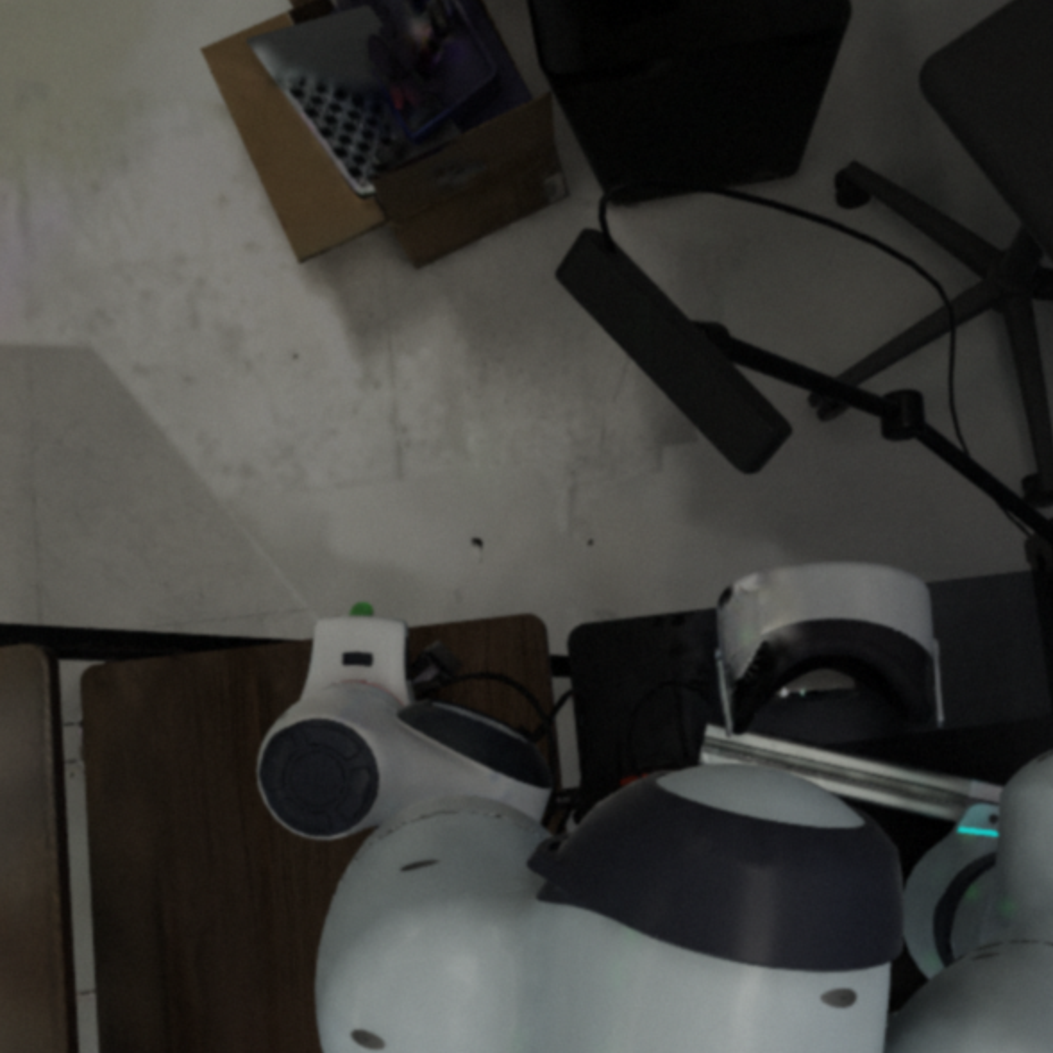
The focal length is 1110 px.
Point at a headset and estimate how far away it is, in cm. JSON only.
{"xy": [857, 608], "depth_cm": 85.3}
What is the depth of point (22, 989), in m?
0.901
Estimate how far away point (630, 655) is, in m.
1.025
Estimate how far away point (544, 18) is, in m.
1.535
